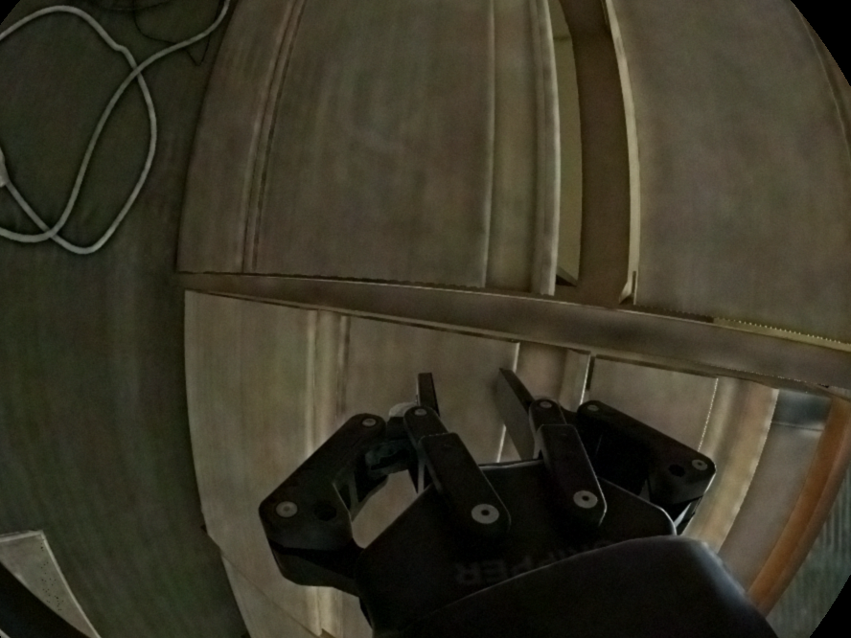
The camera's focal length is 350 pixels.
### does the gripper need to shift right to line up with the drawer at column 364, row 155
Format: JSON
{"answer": false}

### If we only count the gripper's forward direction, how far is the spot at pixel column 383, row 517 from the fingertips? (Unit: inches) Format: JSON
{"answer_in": 0.9}

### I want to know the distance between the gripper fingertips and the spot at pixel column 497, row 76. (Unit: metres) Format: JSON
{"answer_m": 0.197}

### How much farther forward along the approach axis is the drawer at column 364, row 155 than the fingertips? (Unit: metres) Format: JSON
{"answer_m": 0.099}

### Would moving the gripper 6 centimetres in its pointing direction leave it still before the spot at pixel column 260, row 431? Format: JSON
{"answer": true}

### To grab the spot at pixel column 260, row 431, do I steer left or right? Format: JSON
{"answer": "left"}

